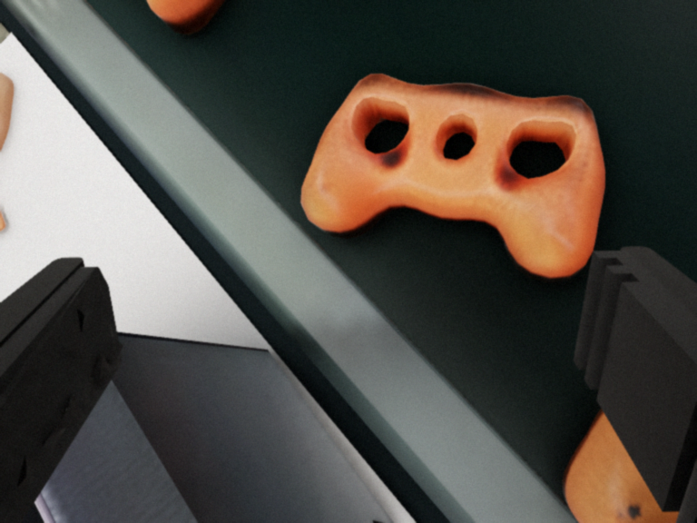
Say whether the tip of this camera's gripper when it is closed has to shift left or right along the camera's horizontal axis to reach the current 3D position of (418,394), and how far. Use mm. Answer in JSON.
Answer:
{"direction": "right", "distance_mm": 34}

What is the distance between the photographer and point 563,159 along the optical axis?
283mm

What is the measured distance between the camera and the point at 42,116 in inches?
14.78

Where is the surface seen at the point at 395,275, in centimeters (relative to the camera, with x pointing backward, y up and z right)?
(-29.3, -0.7, 2.4)

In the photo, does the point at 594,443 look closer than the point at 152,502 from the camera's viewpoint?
No

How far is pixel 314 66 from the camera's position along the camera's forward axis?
33.1cm

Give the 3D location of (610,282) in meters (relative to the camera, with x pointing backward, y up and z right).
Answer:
(-0.063, -0.002, 0.029)

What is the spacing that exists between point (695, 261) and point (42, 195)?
375 mm

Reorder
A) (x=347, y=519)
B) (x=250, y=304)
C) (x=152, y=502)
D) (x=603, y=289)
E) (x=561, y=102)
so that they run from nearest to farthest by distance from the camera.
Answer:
(x=603, y=289)
(x=152, y=502)
(x=347, y=519)
(x=561, y=102)
(x=250, y=304)

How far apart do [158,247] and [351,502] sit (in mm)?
184

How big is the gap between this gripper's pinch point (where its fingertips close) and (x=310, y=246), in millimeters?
235

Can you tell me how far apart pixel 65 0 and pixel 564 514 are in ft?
1.43

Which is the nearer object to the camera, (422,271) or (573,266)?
(573,266)

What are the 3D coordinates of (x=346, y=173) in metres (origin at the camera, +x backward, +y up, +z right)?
(-0.270, 0.042, -0.001)

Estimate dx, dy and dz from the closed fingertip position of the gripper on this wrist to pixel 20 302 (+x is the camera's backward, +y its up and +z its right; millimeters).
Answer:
(12, 2, -35)

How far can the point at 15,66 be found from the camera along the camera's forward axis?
0.39m

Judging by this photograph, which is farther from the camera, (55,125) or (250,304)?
(55,125)

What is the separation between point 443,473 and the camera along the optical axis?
26.5 centimetres

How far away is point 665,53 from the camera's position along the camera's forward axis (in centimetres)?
28.0

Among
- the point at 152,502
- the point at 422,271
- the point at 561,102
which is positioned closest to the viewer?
the point at 152,502

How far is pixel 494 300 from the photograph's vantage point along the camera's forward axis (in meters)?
0.28

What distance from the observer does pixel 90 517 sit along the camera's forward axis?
0.505 ft

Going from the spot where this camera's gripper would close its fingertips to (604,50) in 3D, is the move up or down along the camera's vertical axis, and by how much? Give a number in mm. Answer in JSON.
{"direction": "up", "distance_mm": 115}

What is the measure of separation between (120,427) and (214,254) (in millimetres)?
177

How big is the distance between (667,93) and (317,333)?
8.35 inches

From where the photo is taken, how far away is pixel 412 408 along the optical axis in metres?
0.28

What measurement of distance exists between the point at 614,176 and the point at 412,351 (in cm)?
13.1
